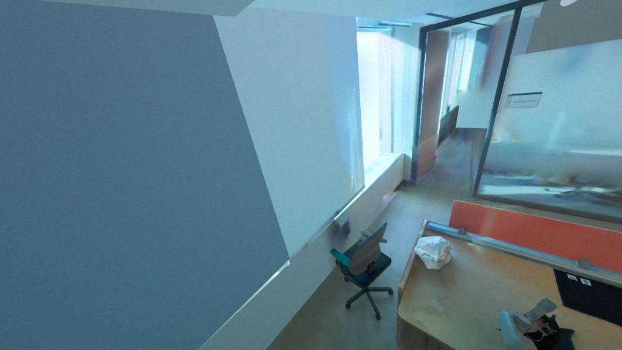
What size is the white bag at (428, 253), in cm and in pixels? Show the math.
True size ~ 30.0 cm
Edges: (416, 253), (450, 253)
Size in pixels = 450 - 416 = 34 px
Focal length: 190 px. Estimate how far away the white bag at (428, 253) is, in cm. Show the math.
Depth = focal length * true size / size in pixels = 190 * 30.0 / 34 = 167.6 cm
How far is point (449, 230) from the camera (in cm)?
179.7
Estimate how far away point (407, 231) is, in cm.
288.8
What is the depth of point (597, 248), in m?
1.26
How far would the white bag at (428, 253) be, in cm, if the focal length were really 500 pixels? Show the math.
Depth = focal length * true size / size in pixels = 500 * 30.0 / 34 = 441.2 cm
